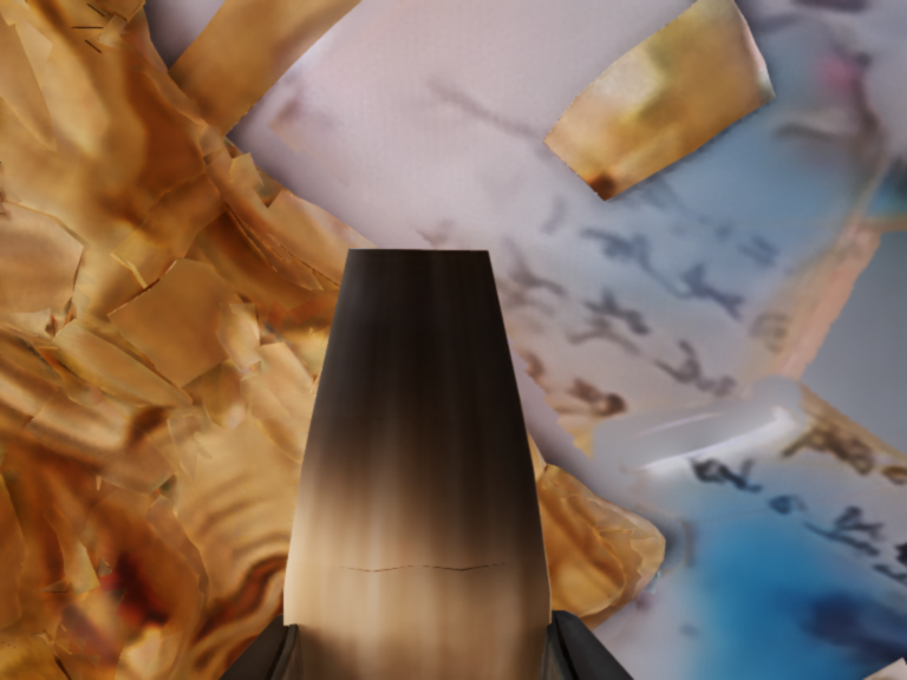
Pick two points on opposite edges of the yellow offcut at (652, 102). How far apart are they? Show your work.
Real size: about 5.1 cm
Opposite edges: (563, 162), (753, 37)
Size in the image = sqrt((753 - 563)^2 + (162 - 37)^2) = 227 px
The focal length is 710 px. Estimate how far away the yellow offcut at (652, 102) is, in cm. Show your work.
Distance = focal length * real size / size in the image = 710 * 5.1 / 227 = 16.0 cm
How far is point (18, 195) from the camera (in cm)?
14.1
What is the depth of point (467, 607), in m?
0.084
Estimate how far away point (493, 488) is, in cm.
8.0
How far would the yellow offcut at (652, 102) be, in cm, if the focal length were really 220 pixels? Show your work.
Distance = focal length * real size / size in the image = 220 * 5.1 / 227 = 4.9 cm
